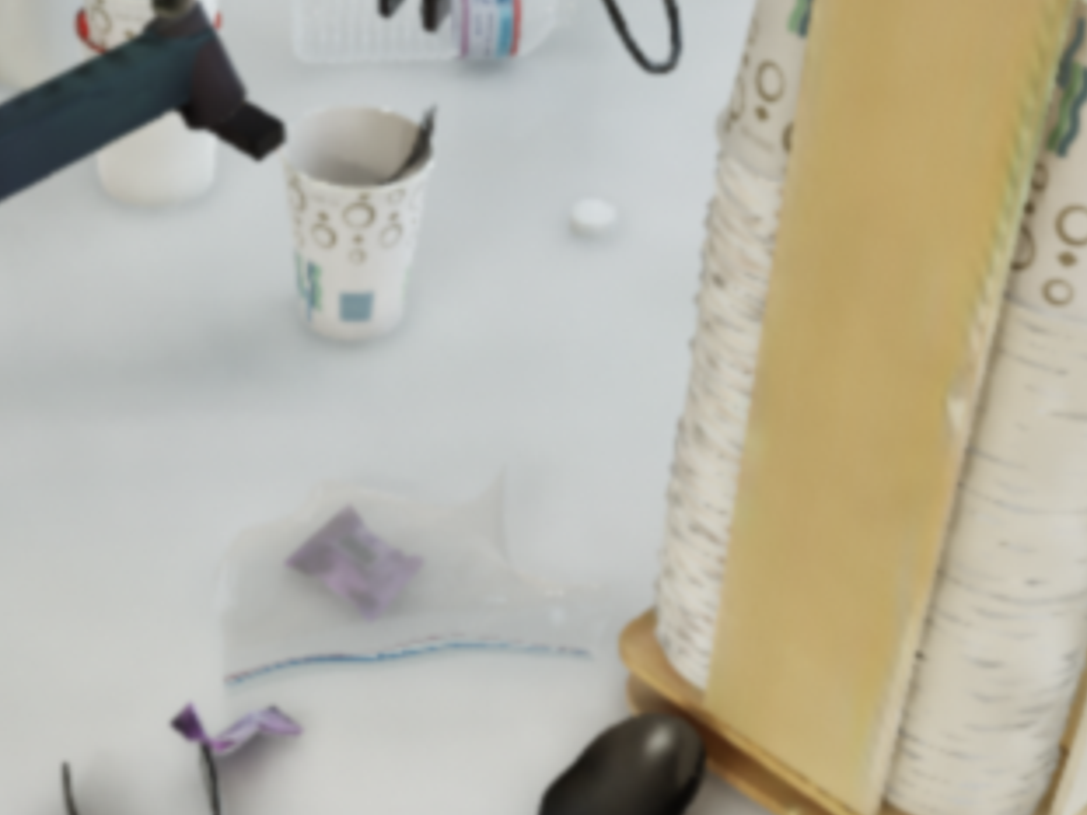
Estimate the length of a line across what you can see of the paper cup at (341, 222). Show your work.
Physical size ≈ 13.1 cm
Endpoints: (318, 331), (366, 105)
Apparent size = sqrt((366 - 318)^2 + (331 - 105)^2) = 231 px
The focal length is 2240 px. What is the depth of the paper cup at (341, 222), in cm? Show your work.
Distance = focal length * physical size / apparent size = 2240 * 13.1 / 231 = 127.0 cm
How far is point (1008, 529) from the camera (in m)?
0.879
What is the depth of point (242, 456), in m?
1.228
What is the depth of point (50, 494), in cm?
120.2
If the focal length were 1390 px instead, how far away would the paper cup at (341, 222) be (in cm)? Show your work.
Distance = focal length * physical size / apparent size = 1390 * 13.1 / 231 = 78.8 cm
